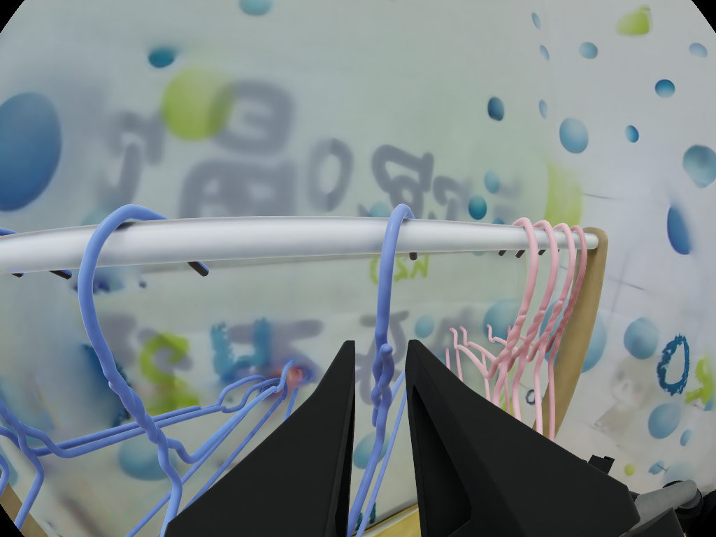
The blue hanger located at (384, 349): more than 130 mm from the lens or not?
A) Yes B) No
B

Camera distance of the clothes rack located at (325, 234)?
A) 161 mm B) 24 mm C) 45 mm D) 86 mm
D

How far is the blue hanger located at (384, 349) from the pink hanger located at (562, 325)?
A) 324 mm B) 159 mm
B

Determine whether the pink hanger located at (562, 325) is positioned at a distance of less than 80 mm from the camera.
A) No B) Yes
A

camera to point (554, 283) distance pls
A) 129 mm B) 65 mm
A

Given point (575, 308) and point (361, 235), return the one closer to the camera.
A) point (361, 235) B) point (575, 308)
A

Next, the distance between point (361, 235) and the clothes rack located at (325, 234).
A) 43 mm B) 23 mm C) 12 mm
C

What distance is point (503, 248) from the camera at?
A) 64 mm B) 33 mm C) 126 mm D) 246 mm
C

